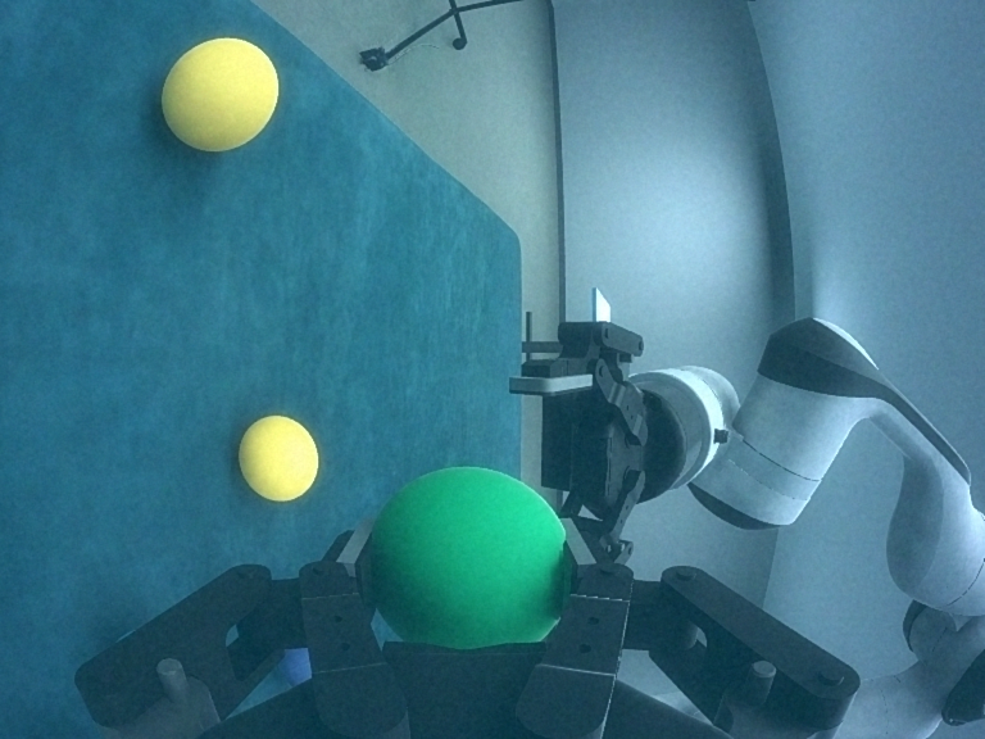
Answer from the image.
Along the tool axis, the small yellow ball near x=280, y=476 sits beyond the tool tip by 3.7 inches.
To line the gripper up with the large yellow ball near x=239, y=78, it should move 4.1 inches left and 7.4 inches up.
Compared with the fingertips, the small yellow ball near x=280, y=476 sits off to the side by 4.1 inches left.
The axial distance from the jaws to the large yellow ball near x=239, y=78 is 1.3 inches.
